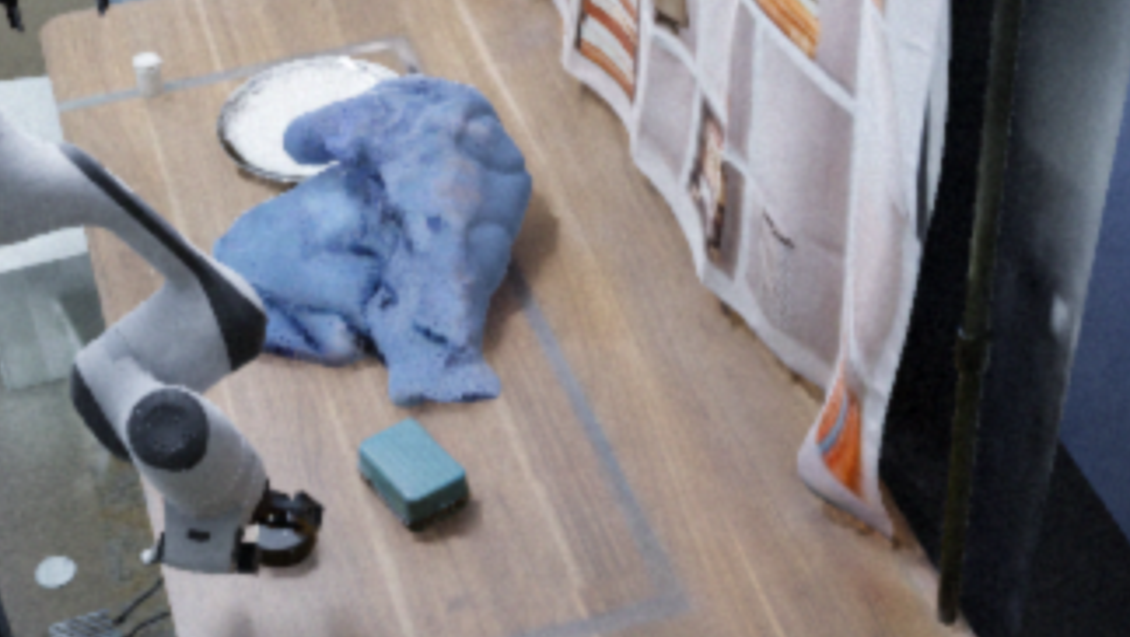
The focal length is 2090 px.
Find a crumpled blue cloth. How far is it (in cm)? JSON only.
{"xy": [330, 253], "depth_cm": 239.6}
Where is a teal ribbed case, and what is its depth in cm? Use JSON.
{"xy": [418, 495], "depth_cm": 211.9}
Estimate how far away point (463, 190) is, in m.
2.350
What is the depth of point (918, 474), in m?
2.194
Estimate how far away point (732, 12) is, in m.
2.155
